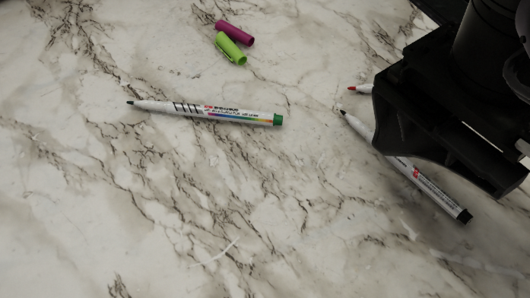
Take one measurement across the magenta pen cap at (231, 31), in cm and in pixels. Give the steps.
Real span ≈ 4.3 cm
Opposite edges: (216, 23), (253, 43)
Span in the image = √((253 - 216)² + (43 - 23)²) = 42 px
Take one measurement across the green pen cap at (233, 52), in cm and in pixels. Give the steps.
Real span ≈ 4.1 cm
Opposite edges: (215, 35), (244, 63)
Span in the image = √((244 - 215)² + (63 - 35)²) = 40 px
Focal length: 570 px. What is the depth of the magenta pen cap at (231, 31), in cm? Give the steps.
Distance = focal length × real span / span in the image = 570 × 4.3 / 42 = 58.4 cm
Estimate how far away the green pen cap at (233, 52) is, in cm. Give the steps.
Distance = focal length × real span / span in the image = 570 × 4.1 / 40 = 58.4 cm
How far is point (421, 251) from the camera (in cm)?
40.2
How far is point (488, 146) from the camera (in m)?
0.325
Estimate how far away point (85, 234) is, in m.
0.414
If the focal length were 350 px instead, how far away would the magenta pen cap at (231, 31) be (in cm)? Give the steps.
Distance = focal length × real span / span in the image = 350 × 4.3 / 42 = 35.8 cm
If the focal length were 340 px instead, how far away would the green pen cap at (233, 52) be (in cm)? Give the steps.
Distance = focal length × real span / span in the image = 340 × 4.1 / 40 = 34.8 cm
